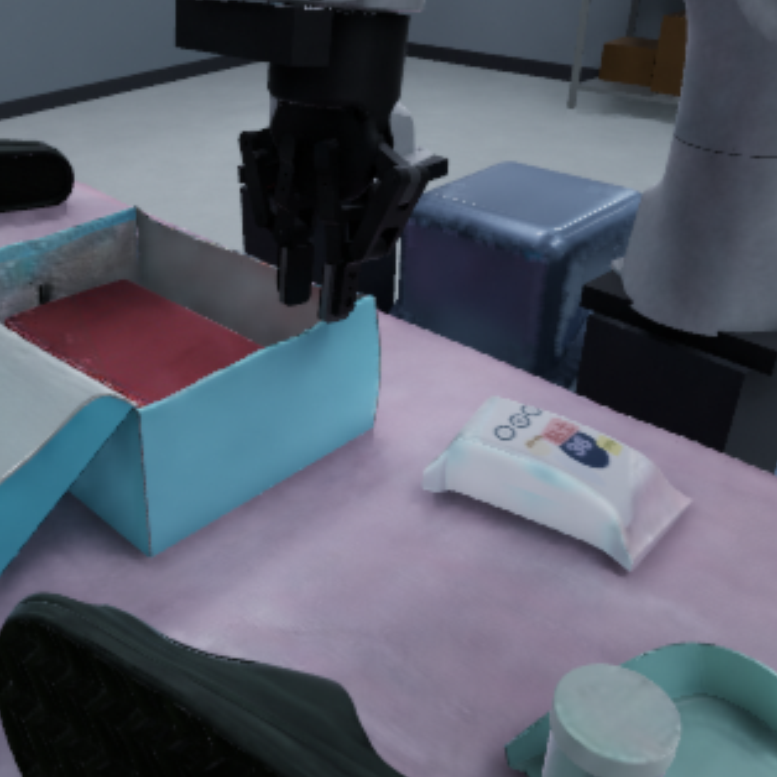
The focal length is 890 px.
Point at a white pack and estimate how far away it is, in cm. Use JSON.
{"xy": [612, 498], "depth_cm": 51.0}
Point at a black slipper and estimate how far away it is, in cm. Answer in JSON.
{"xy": [196, 748], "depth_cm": 31.8}
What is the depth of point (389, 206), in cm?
47.5
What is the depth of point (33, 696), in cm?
36.8
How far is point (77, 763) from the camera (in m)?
0.362
